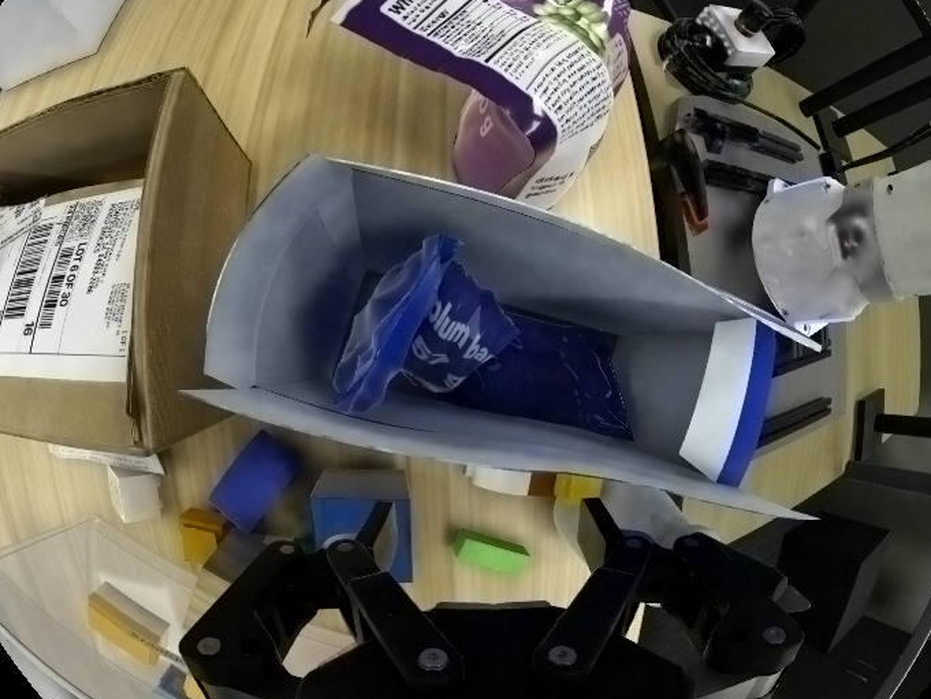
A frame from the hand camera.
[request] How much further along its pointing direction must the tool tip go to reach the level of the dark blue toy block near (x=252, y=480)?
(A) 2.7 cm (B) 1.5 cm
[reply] A
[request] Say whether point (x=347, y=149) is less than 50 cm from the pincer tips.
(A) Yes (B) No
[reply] A
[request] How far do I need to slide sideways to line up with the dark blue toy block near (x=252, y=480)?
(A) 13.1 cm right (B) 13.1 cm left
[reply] B
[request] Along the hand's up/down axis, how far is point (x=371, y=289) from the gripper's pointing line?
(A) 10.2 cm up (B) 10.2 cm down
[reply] A
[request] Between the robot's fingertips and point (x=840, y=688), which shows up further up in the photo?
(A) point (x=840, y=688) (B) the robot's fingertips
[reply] B
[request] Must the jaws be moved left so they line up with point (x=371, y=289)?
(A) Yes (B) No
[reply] A
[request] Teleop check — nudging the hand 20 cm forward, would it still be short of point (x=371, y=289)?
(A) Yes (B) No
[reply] B
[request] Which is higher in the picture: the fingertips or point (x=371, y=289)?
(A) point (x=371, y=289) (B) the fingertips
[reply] A
